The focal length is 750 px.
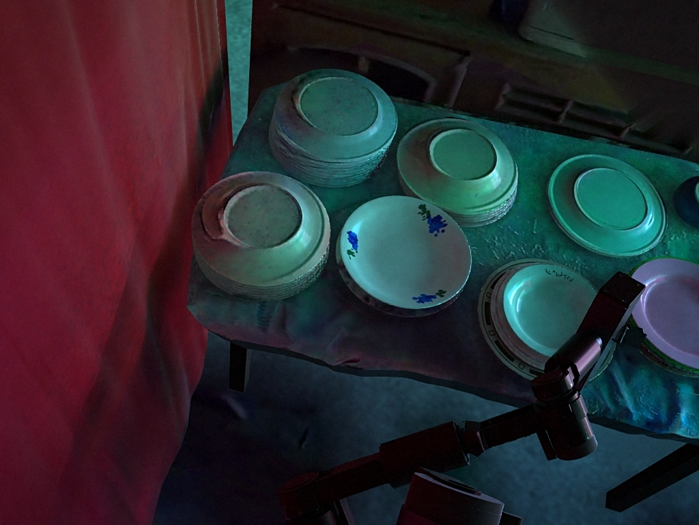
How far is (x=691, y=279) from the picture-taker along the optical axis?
4.568 feet

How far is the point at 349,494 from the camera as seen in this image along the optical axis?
0.981 metres

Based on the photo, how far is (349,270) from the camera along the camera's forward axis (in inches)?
50.68

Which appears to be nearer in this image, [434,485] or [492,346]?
[434,485]

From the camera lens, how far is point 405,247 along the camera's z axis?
1.368 meters

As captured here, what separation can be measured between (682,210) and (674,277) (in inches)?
7.82

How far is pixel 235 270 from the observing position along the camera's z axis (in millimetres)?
1262

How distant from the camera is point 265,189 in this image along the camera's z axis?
1326 mm

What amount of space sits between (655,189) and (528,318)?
0.459m

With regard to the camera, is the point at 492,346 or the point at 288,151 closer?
the point at 492,346

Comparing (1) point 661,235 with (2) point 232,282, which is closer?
(2) point 232,282

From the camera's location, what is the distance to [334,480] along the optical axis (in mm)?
982

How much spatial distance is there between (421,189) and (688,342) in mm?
549

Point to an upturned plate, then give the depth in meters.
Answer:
(596, 202), 1.475 meters

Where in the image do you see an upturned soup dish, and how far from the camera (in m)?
[235, 222], 1.280 m

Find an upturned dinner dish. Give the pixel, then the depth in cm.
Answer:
(351,119), 142.9 cm

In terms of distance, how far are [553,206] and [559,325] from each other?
0.900 feet

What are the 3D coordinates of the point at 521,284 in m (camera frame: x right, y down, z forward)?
(0.305, 0.038, 1.327)

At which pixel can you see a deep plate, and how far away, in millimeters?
[507, 343], 1271 millimeters

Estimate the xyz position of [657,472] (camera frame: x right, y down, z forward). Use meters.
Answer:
(0.696, 0.473, 1.695)

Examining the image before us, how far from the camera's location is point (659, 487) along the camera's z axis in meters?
1.725
